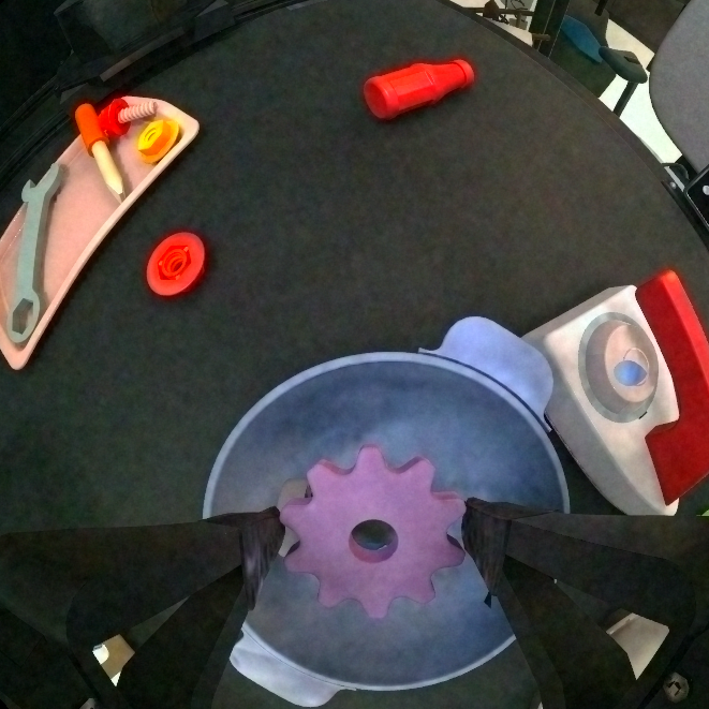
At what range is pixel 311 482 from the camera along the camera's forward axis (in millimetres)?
89

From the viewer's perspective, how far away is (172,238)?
6.50 inches

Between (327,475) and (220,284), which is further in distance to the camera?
(220,284)

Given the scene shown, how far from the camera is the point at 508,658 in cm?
12.2

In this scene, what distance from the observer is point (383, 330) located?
6.34 inches

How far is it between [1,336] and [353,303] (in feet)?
0.862

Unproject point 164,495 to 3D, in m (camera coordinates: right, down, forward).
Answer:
(-0.098, 0.072, 0.151)

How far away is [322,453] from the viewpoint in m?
0.146

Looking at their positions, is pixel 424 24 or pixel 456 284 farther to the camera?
pixel 424 24

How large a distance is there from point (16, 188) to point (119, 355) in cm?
29.6

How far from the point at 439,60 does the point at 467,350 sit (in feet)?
0.842

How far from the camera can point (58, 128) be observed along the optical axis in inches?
8.75

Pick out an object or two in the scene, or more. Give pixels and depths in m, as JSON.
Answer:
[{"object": "toy screwdriver", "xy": [94, 147], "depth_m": 0.181}, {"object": "toy wrench", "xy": [40, 194], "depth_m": 0.183}, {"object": "red toy bottle", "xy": [443, 78], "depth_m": 0.167}, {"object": "toy nut", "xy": [148, 143], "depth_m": 0.178}, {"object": "toy screw", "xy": [115, 118], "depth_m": 0.183}, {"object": "red ring", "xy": [188, 244], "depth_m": 0.163}]

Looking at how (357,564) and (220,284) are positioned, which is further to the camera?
(220,284)

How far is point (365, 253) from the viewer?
6.67 inches

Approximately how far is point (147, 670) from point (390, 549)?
0.234 feet

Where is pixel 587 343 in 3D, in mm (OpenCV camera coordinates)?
(100, -4, 126)

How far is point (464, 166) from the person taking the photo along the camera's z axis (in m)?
0.178
